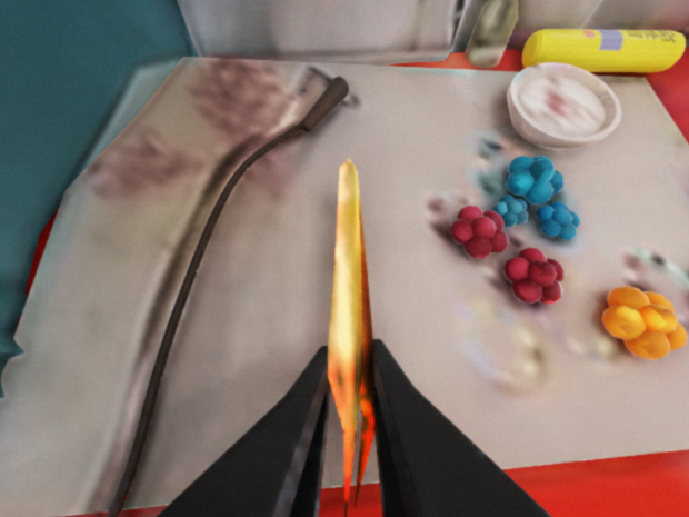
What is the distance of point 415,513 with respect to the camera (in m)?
0.04

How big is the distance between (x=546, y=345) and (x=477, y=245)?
2.12 inches

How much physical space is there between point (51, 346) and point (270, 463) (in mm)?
142

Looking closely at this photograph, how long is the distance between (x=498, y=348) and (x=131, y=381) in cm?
15.9

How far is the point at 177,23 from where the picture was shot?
0.617 ft

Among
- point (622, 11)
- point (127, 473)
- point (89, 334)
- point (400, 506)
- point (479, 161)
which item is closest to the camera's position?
point (400, 506)

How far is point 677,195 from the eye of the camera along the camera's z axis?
15.4 centimetres

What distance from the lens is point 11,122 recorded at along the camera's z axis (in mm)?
128

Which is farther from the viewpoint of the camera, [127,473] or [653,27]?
[653,27]

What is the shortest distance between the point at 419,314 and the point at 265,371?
0.07 metres

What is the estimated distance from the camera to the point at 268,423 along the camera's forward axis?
2.63 inches

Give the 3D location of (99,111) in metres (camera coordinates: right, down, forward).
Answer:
(-0.130, -0.080, 0.162)

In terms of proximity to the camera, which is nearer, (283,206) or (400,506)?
(400,506)

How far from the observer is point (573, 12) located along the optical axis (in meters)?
0.17

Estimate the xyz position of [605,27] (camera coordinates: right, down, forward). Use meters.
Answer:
(0.198, -0.176, 0.200)

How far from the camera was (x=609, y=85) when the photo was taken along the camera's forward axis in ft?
0.60

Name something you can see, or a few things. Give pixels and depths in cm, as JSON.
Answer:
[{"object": "gold tweezers", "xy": [349, 355], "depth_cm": 10.3}, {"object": "dark cable", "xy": [329, 100], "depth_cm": 17.2}, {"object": "flower charm", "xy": [652, 325], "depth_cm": 11.8}]

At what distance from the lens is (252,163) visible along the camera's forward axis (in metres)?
0.17
